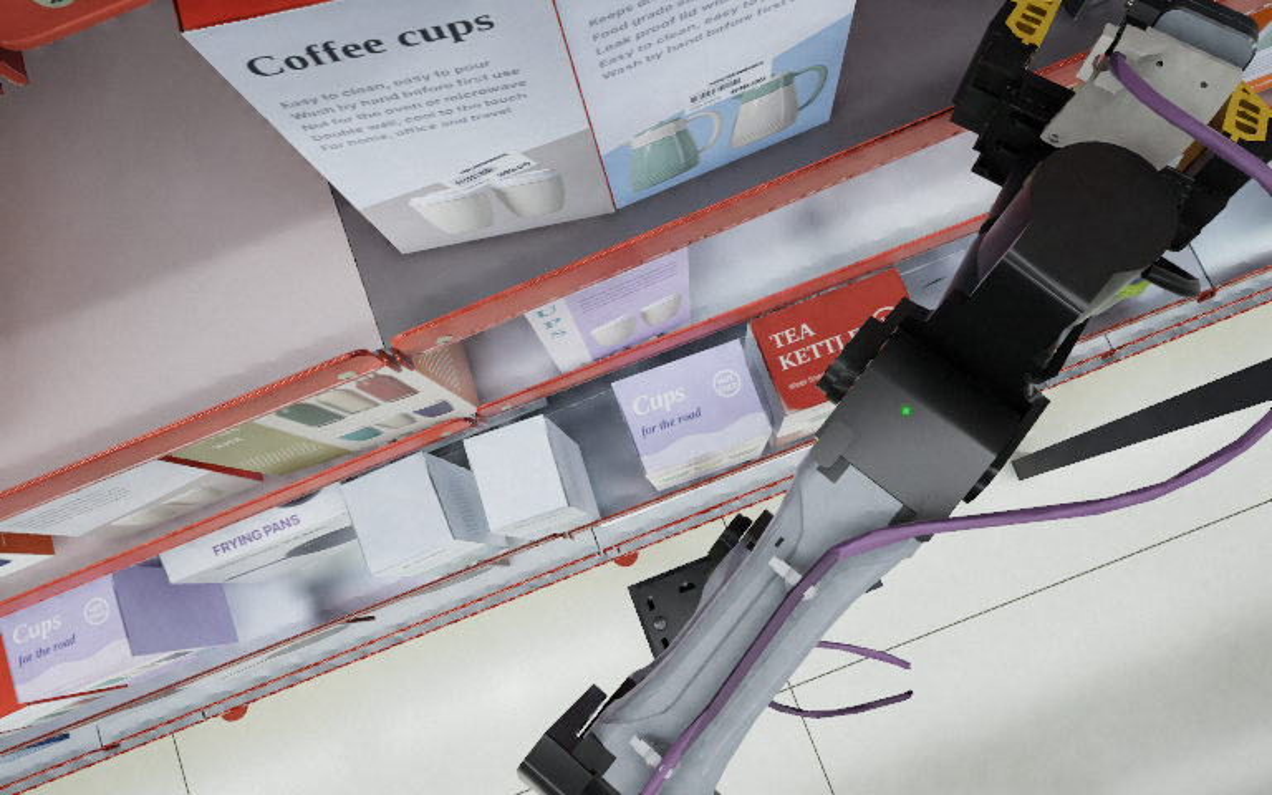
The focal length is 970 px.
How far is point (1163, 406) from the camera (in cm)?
127.5
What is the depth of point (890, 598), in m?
1.912
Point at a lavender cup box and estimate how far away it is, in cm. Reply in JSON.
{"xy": [686, 403], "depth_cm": 97.2}
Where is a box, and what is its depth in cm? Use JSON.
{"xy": [540, 461], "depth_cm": 99.4}
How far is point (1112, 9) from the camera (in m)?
0.611
